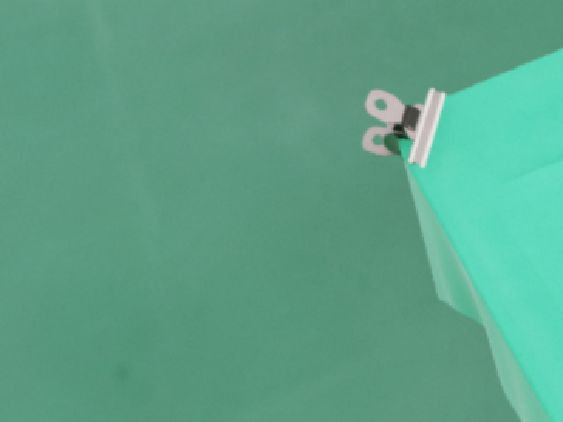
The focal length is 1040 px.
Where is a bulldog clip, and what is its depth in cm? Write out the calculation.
Location: (404, 125)
Endpoints: (366, 110), (436, 130)
Apparent size = √((436 - 366)² + (130 - 110)²) = 73 px
Physical size ≈ 5.8 cm
Distance from the camera = focal length × physical size / apparent size = 1040 × 5.8 / 73 = 82.6 cm
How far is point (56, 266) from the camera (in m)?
1.683
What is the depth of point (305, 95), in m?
1.862
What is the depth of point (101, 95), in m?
1.952
